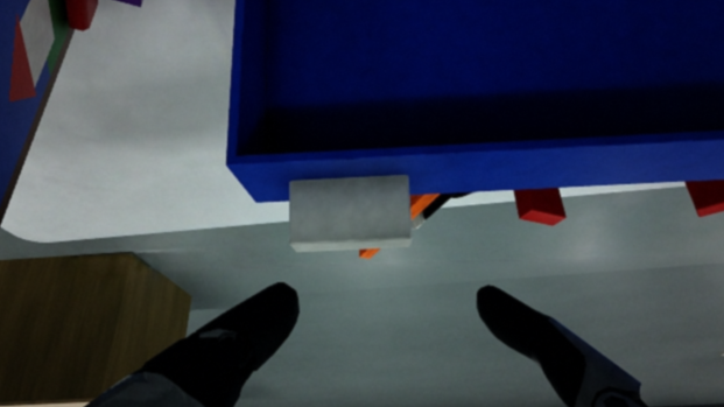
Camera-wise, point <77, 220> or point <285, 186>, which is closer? point <285, 186>
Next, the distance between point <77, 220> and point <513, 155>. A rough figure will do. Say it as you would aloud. twenty-five inches
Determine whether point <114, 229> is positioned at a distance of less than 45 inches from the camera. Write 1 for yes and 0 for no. 1
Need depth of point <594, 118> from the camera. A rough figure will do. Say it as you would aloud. seven inches
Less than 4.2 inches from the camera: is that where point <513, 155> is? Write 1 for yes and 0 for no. 0
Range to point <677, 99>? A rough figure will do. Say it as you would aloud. seven inches
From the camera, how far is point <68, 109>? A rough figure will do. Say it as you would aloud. seventeen inches
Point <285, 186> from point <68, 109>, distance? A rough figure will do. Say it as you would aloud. fifteen inches
